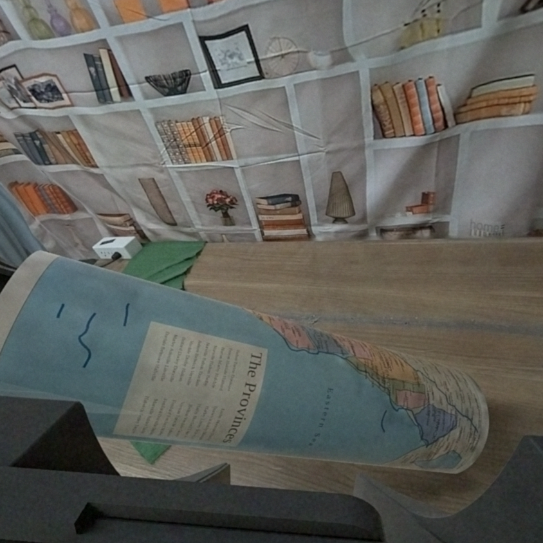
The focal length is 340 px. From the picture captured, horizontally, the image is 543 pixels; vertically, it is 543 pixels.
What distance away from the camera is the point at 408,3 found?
53.7 cm

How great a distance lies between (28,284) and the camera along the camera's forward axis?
22.6 centimetres

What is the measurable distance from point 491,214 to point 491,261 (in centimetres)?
10.6

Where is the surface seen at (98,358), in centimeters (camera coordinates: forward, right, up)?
(22.4, -11.0, -5.5)

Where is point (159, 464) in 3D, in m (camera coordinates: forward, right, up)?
(0.579, -0.185, -0.323)

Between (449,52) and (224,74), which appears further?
(224,74)

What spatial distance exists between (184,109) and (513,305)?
2.612 ft

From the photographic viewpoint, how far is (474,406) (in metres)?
0.350

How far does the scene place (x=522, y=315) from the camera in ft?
1.870

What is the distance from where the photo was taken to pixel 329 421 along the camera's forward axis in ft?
0.925

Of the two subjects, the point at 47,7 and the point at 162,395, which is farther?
the point at 47,7

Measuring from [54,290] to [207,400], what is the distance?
0.125 m

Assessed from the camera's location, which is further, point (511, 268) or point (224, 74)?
point (224, 74)

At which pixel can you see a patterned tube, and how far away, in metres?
[328,400], 0.282 metres

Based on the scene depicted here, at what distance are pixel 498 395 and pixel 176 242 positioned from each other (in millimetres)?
945

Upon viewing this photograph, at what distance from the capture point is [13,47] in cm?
82.1

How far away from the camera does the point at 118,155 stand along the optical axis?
93.3cm

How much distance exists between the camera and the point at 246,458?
1.772 feet
